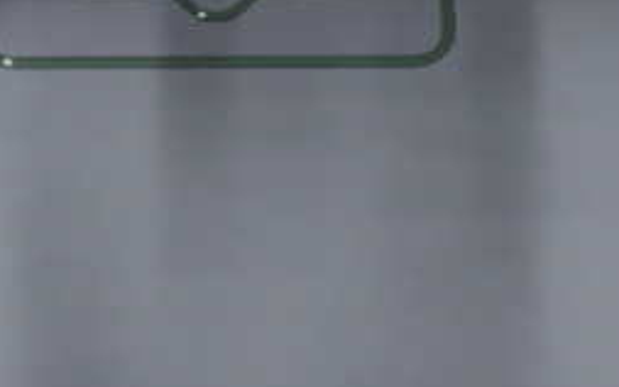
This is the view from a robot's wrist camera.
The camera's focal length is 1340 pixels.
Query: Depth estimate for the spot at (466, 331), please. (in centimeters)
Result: Estimated at 14.3cm.
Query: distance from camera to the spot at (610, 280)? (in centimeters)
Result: 14.5cm or so.
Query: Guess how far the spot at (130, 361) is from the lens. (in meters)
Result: The camera is 0.141m from the spot at (130, 361).
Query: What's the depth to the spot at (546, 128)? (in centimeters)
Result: That's 15.0cm.
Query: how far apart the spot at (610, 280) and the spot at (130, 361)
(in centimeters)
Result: Best guess: 5.2cm.
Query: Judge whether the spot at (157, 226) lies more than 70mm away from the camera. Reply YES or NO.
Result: YES
